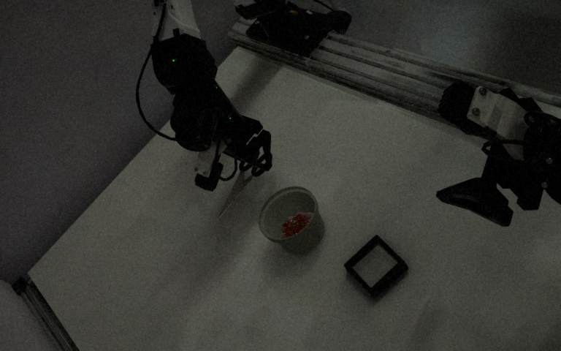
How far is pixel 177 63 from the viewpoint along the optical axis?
852 mm

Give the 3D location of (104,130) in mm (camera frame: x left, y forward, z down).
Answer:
(399, 1289, -102)

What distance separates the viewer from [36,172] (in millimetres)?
1217

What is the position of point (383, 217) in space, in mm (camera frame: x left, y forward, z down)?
(-167, 914, 68)

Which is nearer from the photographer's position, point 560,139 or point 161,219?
point 560,139

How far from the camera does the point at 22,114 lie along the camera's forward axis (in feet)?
3.781

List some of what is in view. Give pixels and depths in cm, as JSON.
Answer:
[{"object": "scissors", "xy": [237, 187], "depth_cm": 103.4}, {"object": "plastic tub", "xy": [285, 200], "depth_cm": 96.9}]

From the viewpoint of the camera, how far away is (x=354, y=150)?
1.020 m

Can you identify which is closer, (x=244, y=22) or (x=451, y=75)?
(x=451, y=75)

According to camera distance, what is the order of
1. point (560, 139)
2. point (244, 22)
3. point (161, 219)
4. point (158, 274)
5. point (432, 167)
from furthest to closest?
point (244, 22) → point (161, 219) → point (158, 274) → point (432, 167) → point (560, 139)

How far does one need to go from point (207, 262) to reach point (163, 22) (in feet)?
1.399

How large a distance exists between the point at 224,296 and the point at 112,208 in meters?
0.400

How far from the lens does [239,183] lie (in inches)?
40.90

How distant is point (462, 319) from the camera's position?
0.769 m

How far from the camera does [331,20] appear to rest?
4.016ft

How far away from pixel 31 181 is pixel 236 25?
1.955 feet

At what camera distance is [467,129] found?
56.4 cm

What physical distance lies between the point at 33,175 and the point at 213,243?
457mm
